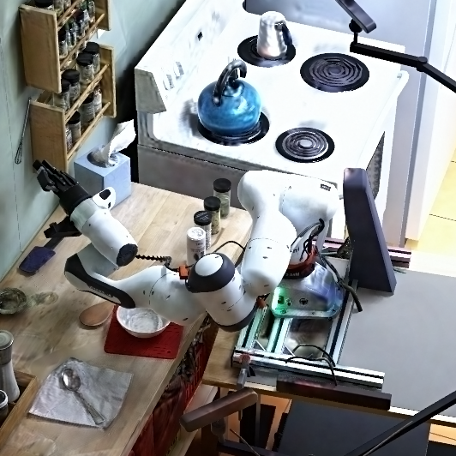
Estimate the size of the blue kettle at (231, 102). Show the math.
Physical size ≈ 18.4 cm
Opposite edges: (211, 131), (247, 82)
Size in pixels = √((247 − 211)² + (131 − 82)²) = 61 px
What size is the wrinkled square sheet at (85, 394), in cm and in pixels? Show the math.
Physical size ≈ 20.5 cm
Opposite edges: (43, 383), (121, 404)
Size in pixels = √((121 − 43)² + (404 − 383)²) = 81 px
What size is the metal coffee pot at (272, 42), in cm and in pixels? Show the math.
Physical size ≈ 15.1 cm
Opposite edges: (274, 12), (274, 59)
Size in pixels = 59 − 12 = 47 px
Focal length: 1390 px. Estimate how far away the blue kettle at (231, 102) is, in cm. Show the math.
Depth = focal length × physical size ÷ size in pixels = 1390 × 18.4 ÷ 61 = 419.3 cm
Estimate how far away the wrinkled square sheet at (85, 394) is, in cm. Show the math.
Depth = focal length × physical size ÷ size in pixels = 1390 × 20.5 ÷ 81 = 351.8 cm
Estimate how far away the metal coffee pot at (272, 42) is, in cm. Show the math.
Depth = focal length × physical size ÷ size in pixels = 1390 × 15.1 ÷ 47 = 446.6 cm
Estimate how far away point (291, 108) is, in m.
4.29
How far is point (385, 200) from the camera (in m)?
4.95
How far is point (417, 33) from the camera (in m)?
4.60
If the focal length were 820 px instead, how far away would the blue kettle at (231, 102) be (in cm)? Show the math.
Depth = focal length × physical size ÷ size in pixels = 820 × 18.4 ÷ 61 = 247.3 cm
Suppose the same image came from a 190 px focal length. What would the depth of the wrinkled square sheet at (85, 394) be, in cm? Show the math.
Depth = focal length × physical size ÷ size in pixels = 190 × 20.5 ÷ 81 = 48.1 cm
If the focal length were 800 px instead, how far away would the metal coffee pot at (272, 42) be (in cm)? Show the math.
Depth = focal length × physical size ÷ size in pixels = 800 × 15.1 ÷ 47 = 257.0 cm
